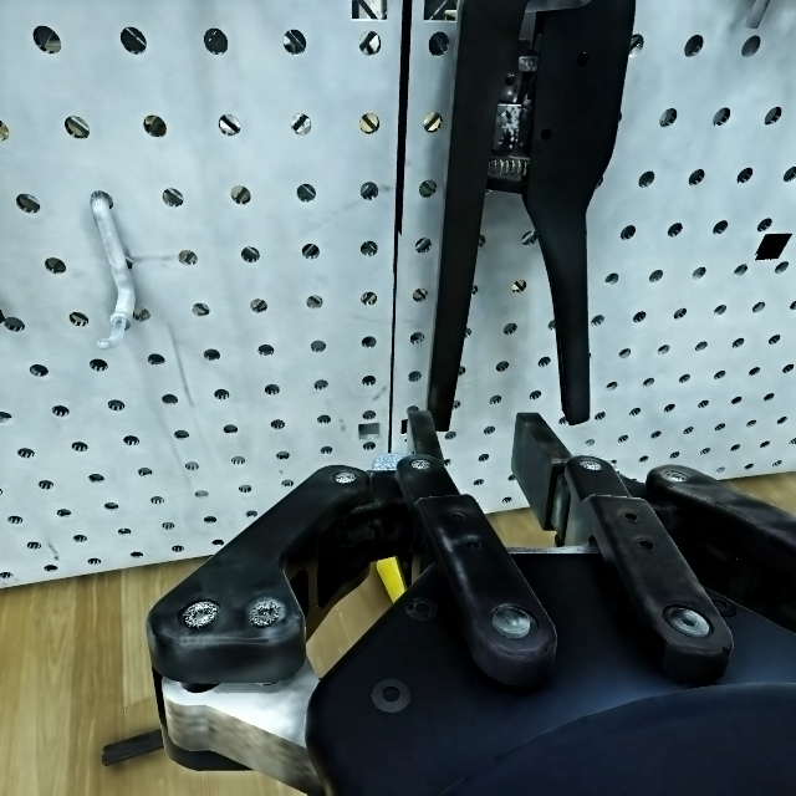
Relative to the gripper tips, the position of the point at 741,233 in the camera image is higher.
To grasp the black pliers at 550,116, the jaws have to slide right.
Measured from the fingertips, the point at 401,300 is 9.9 centimeters away.
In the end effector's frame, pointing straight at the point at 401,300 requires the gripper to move up.
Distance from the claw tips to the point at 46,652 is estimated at 30.0 centimeters.
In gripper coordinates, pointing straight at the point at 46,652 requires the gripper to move down.
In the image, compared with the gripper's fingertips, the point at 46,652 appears lower.
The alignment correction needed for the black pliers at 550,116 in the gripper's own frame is 2.9 centimeters to the right and 10.1 centimeters up.
